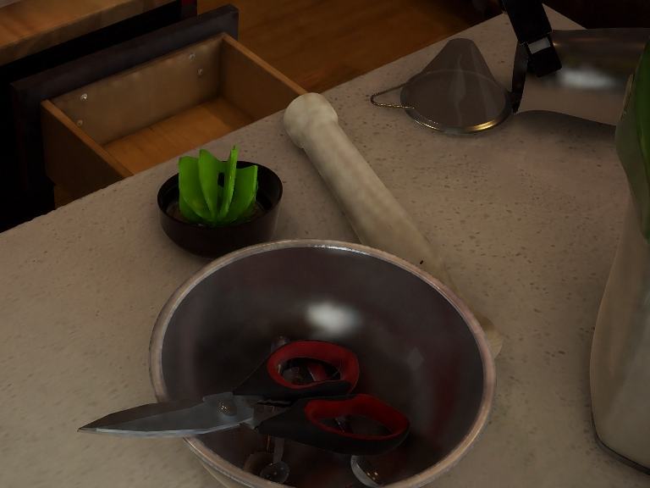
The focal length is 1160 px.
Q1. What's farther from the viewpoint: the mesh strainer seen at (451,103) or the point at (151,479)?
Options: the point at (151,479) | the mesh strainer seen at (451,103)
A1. the mesh strainer seen at (451,103)

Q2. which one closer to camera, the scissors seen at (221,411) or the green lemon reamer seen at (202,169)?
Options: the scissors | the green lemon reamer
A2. the scissors

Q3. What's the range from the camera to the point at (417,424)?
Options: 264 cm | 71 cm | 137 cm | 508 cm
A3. 71 cm

